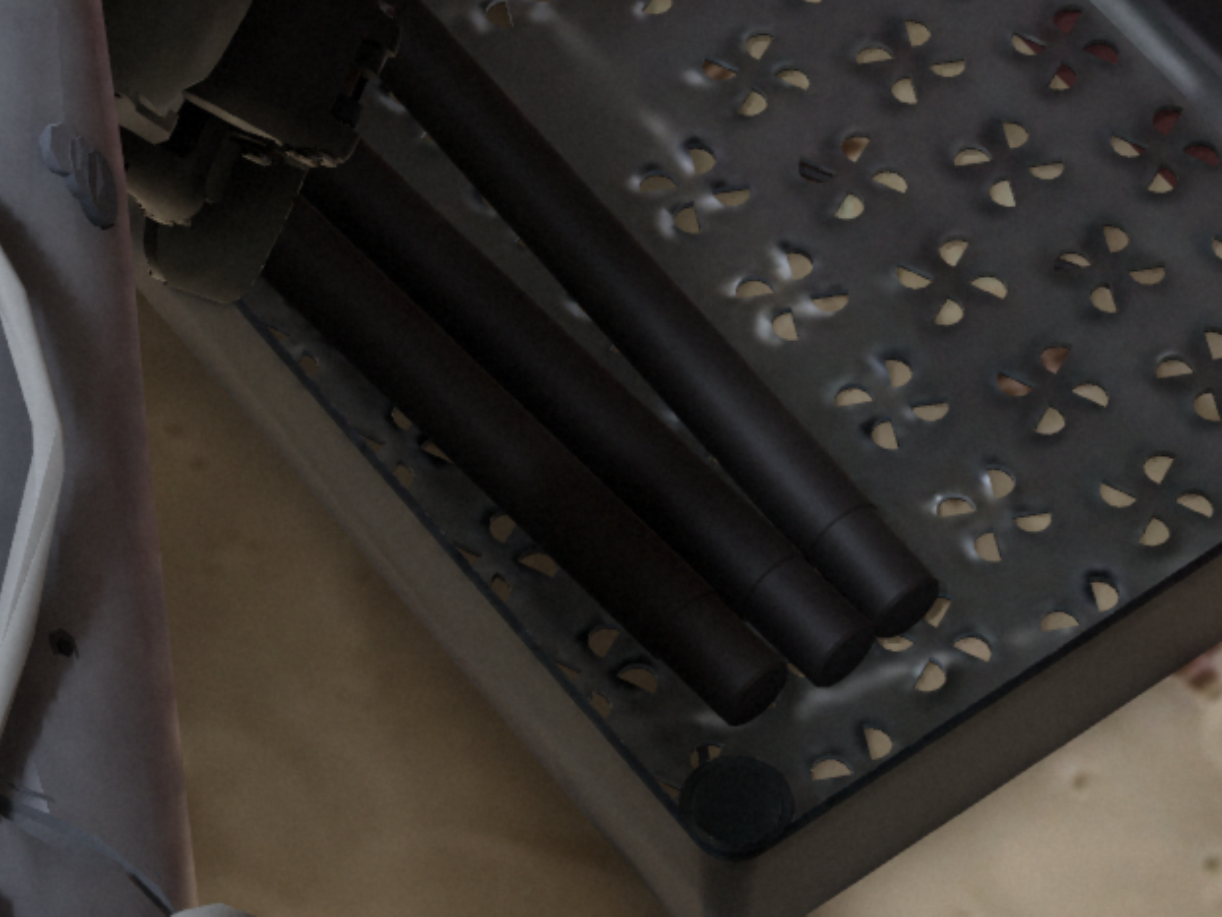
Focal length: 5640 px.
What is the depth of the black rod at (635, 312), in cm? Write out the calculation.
Real size ≈ 1.4 cm
Opposite edges: (608, 338), (672, 280)
Size in pixels = √((672 − 608)² + (338 − 280)²) = 86 px
Depth = focal length × real size ÷ size in pixels = 5640 × 1.4 ÷ 86 = 91.8 cm
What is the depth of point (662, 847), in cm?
82.2
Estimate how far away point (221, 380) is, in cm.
88.6
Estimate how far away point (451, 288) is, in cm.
88.0
